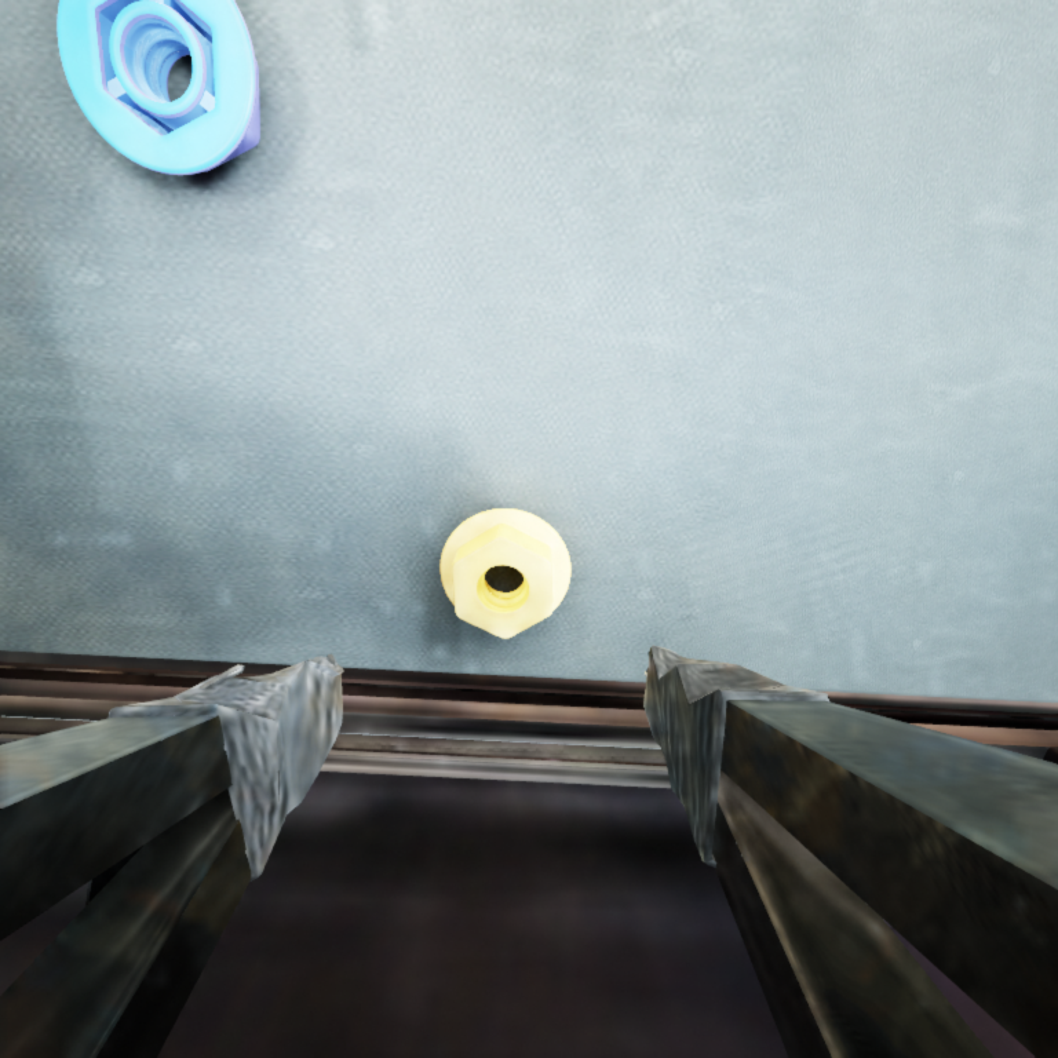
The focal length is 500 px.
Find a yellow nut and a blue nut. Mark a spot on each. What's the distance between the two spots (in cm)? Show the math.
Yellow nut: pixel (526, 540), depth ≈ 12.3 cm
Blue nut: pixel (127, 102), depth ≈ 9.4 cm
Difference across the image ≈ 11.2 cm
Depth difference = 12.3 − 9.4 = 2.9 cm
Straight-line distance = √(difference across the image² + depth difference²) = √(11.2² + 2.9²) = 11.6 cm
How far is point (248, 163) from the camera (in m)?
0.105
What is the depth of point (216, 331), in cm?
11.6
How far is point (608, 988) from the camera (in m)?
0.095
